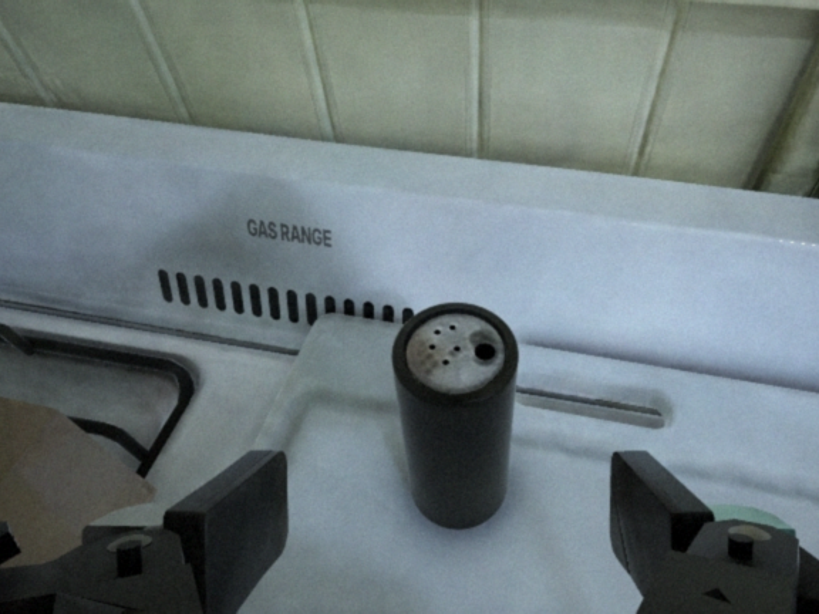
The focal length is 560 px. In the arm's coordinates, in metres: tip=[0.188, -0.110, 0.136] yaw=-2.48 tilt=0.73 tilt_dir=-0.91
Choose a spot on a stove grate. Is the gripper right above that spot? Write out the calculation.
Stove grate: pixel (135, 451)
Where the gripper would land: (456, 592)
Offset right in the image ≈ -0.163 m
Offset up in the image ≈ 0.072 m
Image right, in the arm's axes = (cos(yaw), sin(yaw)) = (cos(-2.48), sin(-2.48)) = (-0.789, -0.614)
Image up, in the arm's axes = (-sin(yaw), cos(yaw)) = (0.614, -0.789)
Move = offset right · image right + offset up · image up = -0.163 · (-0.789, -0.614) + 0.072 · (0.614, -0.789) = (0.173, 0.043) m
New position = tip + move = (0.188, -0.110) + (0.173, 0.043) = (0.361, -0.067) m
Length of the move = √(0.173² + 0.043²) = 0.178 m
Lined up (within 0.02 m)? 0.178 ≥ 0.02, so no
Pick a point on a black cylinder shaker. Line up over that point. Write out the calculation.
Black cylinder shaker: pixel (471, 466)
Where the gripper would land: (456, 592)
Offset right in the image ≈ 0.005 m
Offset up in the image ≈ 0.025 m
Image right, in the arm's axes = (cos(yaw), sin(yaw)) = (cos(-2.48), sin(-2.48)) = (-0.789, -0.614)
Image up, in the arm's axes = (-sin(yaw), cos(yaw)) = (0.614, -0.789)
Move = offset right · image right + offset up · image up = 0.005 · (-0.789, -0.614) + 0.025 · (0.614, -0.789) = (0.011, -0.023) m
New position = tip + move = (0.188, -0.110) + (0.011, -0.023) = (0.199, -0.133) m
Length of the move = √(0.011² + (-0.023)²) = 0.025 m
Lined up before moving (within 0.02 m)? 0.025 ≥ 0.02, so no
